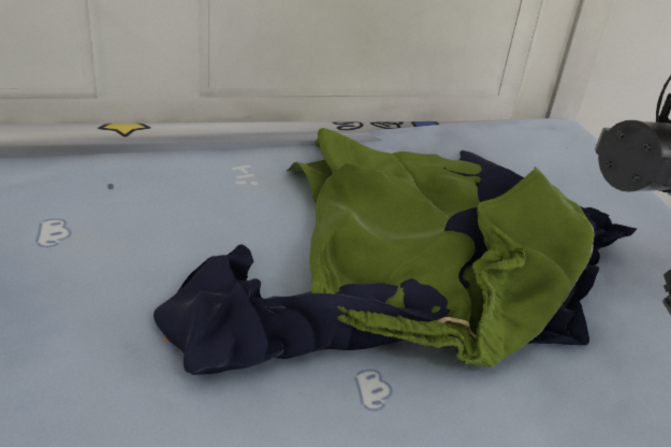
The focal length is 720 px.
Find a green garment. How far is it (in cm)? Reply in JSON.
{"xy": [525, 261], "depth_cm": 77.0}
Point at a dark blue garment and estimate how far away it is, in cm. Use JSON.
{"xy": [210, 339], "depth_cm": 66.3}
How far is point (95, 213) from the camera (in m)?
0.855
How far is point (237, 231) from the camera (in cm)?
87.1
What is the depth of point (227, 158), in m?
1.003
